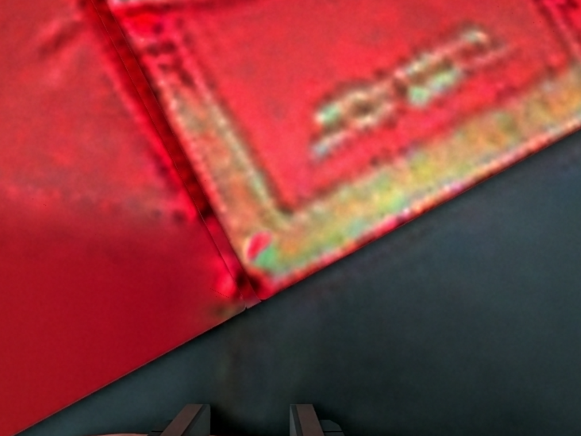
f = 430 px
The camera sees the spot at pixel (475, 410) at a depth of 138 mm.
The camera sees the spot at pixel (238, 276) at a depth of 138 mm.
The camera sees the spot at pixel (570, 156) at a depth of 152 mm.
The camera sees the spot at pixel (148, 120) at a depth of 144 mm.
The camera sees the spot at pixel (525, 397) at a depth of 139 mm.
The camera sees the spot at pixel (29, 421) at a depth of 128 mm.
In the real scene, the spot at pixel (238, 276) and the spot at pixel (427, 208) are separated by 65 mm, point to point.
